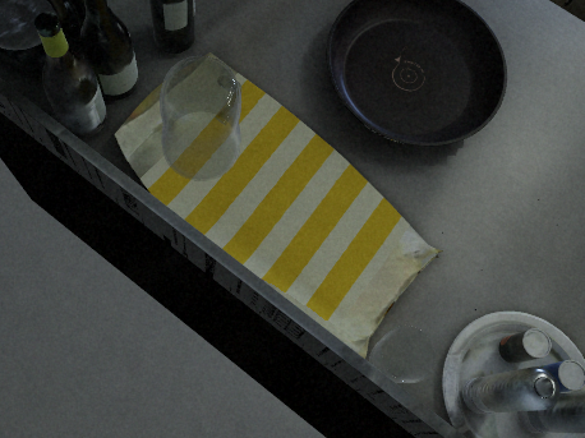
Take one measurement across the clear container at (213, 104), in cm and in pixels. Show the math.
Actual span ≈ 10.9 cm
Opposite edges: (162, 118), (239, 118)
Apparent span = 239 - 162 = 77 px
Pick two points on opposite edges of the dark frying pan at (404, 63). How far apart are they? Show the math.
Actual span ≈ 29.2 cm
Opposite edges: (326, 61), (483, 19)
Apparent span = √((483 - 326)² + (61 - 19)²) = 163 px
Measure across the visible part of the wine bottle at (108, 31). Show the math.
Actual span ≈ 7.6 cm
Opposite edges: (80, 45), (125, 24)
Apparent span = √((125 - 80)² + (45 - 24)²) = 50 px
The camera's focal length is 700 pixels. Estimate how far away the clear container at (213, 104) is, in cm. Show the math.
Distance from the camera = focal length × actual span / apparent span = 700 × 10.9 / 77 = 99.1 cm
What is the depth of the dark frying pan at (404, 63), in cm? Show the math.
Distance from the camera = focal length × actual span / apparent span = 700 × 29.2 / 163 = 125.4 cm
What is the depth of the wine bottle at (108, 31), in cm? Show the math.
Distance from the camera = focal length × actual span / apparent span = 700 × 7.6 / 50 = 106.4 cm
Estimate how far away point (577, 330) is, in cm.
109.1
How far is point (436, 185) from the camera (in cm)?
117.0
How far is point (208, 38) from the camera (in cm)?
125.2
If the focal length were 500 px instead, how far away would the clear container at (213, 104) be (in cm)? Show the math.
Distance from the camera = focal length × actual span / apparent span = 500 × 10.9 / 77 = 70.8 cm
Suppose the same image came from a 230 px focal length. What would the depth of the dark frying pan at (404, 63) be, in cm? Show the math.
Distance from the camera = focal length × actual span / apparent span = 230 × 29.2 / 163 = 41.2 cm
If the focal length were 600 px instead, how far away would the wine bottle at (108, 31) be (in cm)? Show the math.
Distance from the camera = focal length × actual span / apparent span = 600 × 7.6 / 50 = 91.2 cm
